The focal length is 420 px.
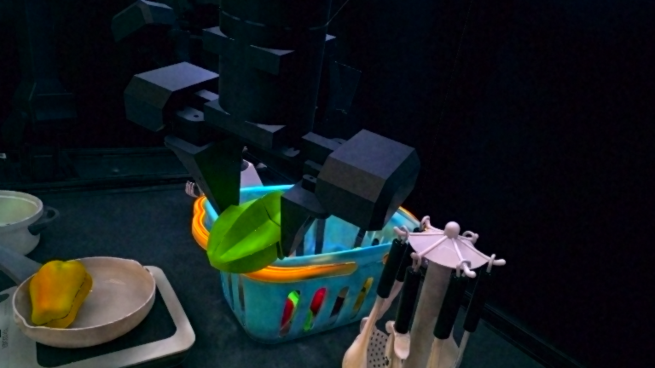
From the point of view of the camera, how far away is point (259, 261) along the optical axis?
11.37 inches

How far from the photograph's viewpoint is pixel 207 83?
280 millimetres

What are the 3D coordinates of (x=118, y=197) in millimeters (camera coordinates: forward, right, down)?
(744, -367, 23)

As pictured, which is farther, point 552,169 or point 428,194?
point 428,194

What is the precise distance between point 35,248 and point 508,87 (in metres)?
0.65

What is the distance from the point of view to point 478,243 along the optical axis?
0.59 meters

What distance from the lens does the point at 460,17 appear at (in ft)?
1.83

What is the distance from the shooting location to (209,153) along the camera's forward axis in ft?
0.89

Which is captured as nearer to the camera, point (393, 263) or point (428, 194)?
point (393, 263)

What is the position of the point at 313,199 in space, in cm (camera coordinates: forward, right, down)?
(23.9, -0.8, 0.9)

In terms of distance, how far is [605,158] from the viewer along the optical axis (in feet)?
1.51

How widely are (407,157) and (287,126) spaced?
0.222 ft

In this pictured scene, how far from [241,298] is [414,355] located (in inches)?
8.83

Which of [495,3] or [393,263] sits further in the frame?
[495,3]

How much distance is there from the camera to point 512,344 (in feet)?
1.77

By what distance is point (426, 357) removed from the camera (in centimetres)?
34.5

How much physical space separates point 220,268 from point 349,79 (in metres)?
0.15
